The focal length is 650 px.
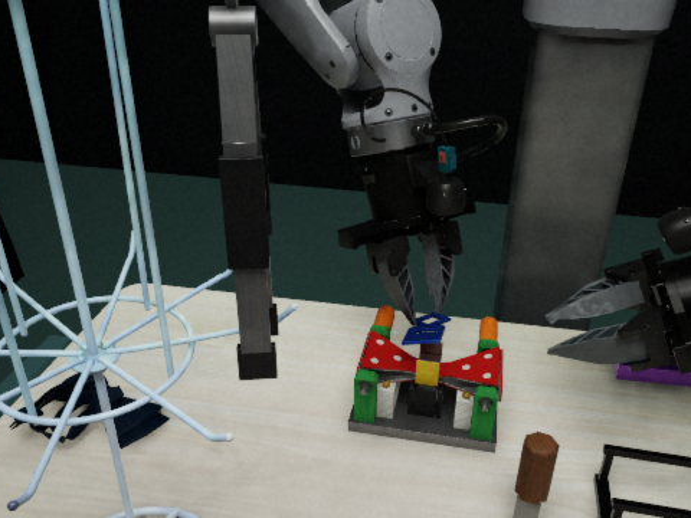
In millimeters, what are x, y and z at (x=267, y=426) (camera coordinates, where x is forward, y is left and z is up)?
(590, 70, -150)

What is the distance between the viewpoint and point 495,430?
56.8cm

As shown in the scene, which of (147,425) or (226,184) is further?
(147,425)

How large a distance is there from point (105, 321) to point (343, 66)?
0.287m

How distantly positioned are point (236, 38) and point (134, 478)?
405 millimetres

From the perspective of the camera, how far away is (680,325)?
0.455 meters

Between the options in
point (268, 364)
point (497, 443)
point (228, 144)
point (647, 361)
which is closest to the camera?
point (228, 144)

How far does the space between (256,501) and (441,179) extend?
29.6 cm

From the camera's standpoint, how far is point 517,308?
0.842 m

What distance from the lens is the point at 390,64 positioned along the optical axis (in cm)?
52.4

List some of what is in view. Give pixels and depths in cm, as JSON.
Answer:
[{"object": "yellow strip", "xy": [428, 376], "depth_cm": 56.9}, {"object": "rack", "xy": [603, 502], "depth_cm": 50.3}, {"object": "blue slotted plate", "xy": [436, 333], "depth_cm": 57.2}, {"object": "jig", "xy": [445, 420], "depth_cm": 57.9}, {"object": "wire display stand", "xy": [98, 350], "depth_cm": 35.3}]

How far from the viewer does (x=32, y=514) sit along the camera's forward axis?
50.8cm

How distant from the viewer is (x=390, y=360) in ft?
1.906

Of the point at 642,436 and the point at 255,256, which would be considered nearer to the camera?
the point at 255,256

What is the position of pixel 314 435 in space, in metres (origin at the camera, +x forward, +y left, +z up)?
(0.580, 0.027, -0.156)

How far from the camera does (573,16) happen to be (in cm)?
65.1

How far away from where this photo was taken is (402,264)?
1.890 feet

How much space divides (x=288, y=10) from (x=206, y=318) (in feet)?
1.151
